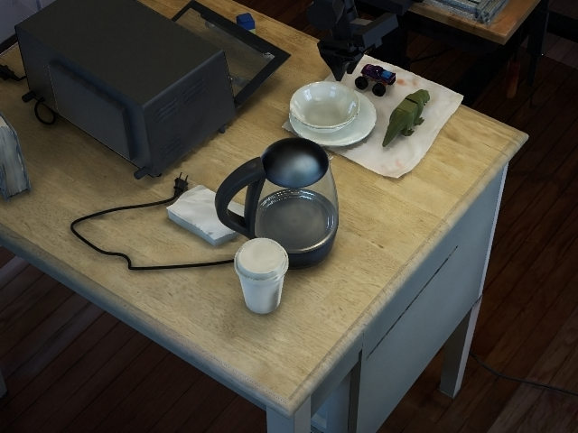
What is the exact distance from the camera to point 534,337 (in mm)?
2978

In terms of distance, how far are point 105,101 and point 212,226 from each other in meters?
0.30

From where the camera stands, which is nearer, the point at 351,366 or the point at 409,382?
the point at 351,366

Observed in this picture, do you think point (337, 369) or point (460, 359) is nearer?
point (337, 369)

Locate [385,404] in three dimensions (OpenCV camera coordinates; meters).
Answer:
(0.198, 0.388, 2.300)

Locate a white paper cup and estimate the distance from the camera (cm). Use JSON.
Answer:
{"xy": [258, 303], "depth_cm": 188.1}

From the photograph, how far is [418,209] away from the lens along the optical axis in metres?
2.07

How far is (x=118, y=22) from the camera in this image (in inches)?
83.56

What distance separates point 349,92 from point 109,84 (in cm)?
49.2

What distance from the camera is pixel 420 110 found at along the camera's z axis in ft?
7.18

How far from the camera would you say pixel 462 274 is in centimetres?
235.6

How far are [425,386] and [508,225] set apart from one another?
62.8 cm

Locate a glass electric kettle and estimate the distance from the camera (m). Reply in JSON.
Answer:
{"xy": [296, 216], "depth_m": 1.867}

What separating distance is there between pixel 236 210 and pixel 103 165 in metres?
0.29

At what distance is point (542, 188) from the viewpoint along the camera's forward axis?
3.35m

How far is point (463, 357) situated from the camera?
2731 mm

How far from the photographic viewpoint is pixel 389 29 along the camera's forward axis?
205.8cm

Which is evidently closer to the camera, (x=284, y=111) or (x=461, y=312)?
(x=284, y=111)

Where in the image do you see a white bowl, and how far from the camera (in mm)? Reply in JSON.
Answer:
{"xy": [316, 109], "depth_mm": 2230}

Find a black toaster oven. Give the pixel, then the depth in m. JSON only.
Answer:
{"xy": [200, 76], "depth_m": 2.051}

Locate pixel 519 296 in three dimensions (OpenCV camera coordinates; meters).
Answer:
(0.635, 0.220, 3.074)
